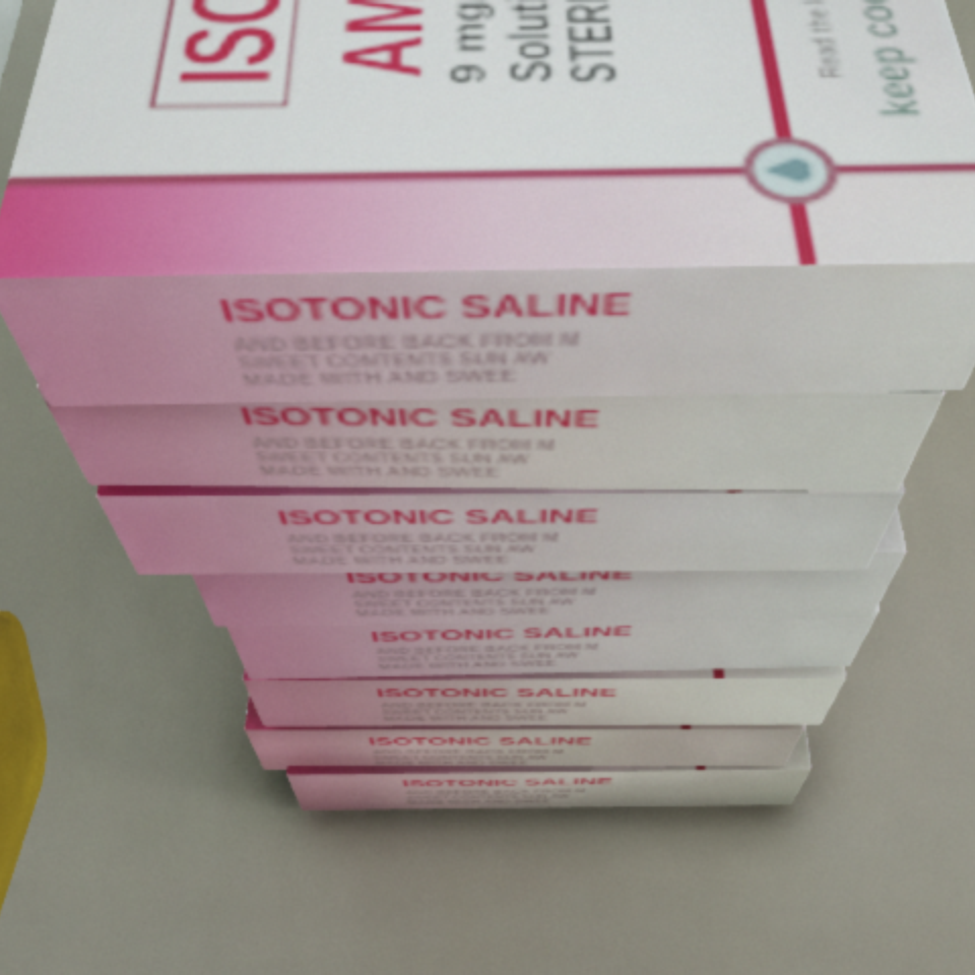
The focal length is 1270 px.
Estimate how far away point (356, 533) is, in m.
0.18
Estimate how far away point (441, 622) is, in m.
0.21
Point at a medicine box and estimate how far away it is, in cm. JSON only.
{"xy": [449, 791], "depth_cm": 27.9}
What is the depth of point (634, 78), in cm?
15.2
